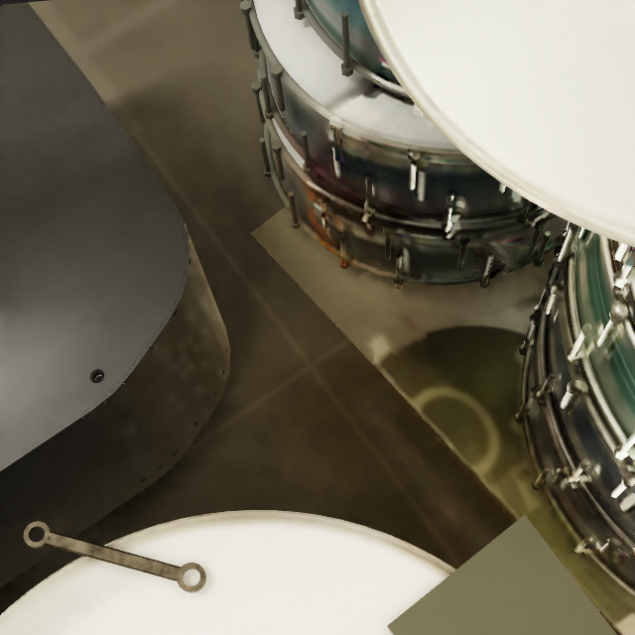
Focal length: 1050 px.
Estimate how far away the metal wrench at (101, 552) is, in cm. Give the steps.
Actual size ~ 14.5 cm
Endpoints: (23, 532), (206, 581)
Size in pixels = sqrt((206 - 23)**2 + (581 - 532)**2) = 189 px
Depth = focal length * actual size / size in pixels = 1050 * 14.5 / 189 = 80.6 cm
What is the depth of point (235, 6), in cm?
155.2
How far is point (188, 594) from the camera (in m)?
0.791
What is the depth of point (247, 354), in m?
1.353
